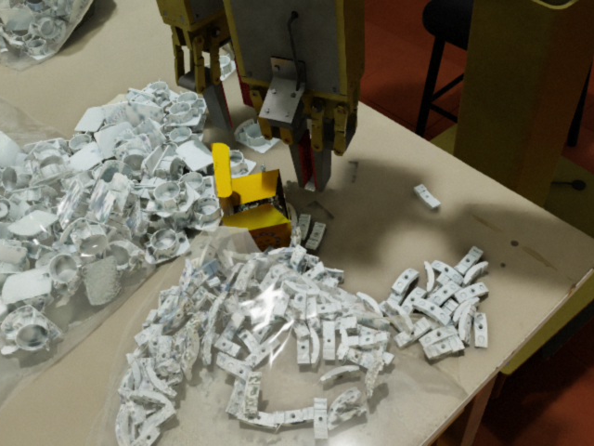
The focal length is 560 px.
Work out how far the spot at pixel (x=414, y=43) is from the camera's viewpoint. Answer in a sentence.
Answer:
In this image, the depth of the spot at pixel (x=414, y=43) is roughly 2084 millimeters.
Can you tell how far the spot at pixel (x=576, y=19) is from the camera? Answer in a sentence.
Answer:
The camera is separated from the spot at pixel (x=576, y=19) by 753 millimeters.
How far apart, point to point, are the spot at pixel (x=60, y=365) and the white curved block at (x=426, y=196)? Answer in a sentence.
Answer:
The distance separating the spot at pixel (x=60, y=365) and the white curved block at (x=426, y=196) is roughly 353 millimeters.
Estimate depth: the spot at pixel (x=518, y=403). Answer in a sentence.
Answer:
The spot at pixel (x=518, y=403) lies at roughly 1208 millimeters from the camera.
